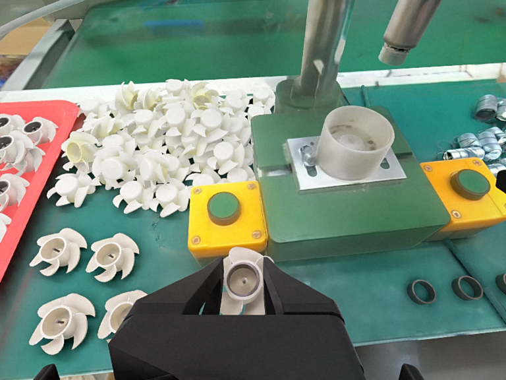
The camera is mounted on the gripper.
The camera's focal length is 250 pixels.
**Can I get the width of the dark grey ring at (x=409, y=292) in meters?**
0.023

